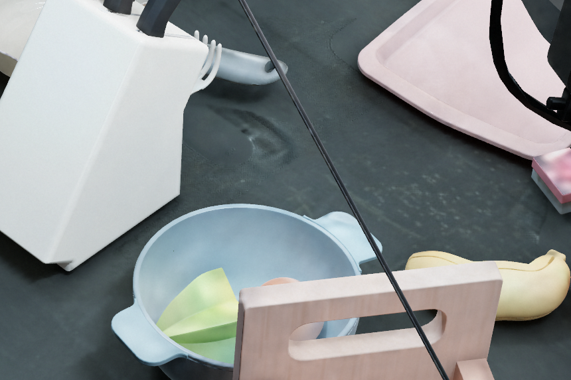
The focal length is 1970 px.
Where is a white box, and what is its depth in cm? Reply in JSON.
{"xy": [114, 90], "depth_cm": 104.8}
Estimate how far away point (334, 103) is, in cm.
122.1
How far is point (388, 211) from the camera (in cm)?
114.9
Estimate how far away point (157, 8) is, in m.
1.05
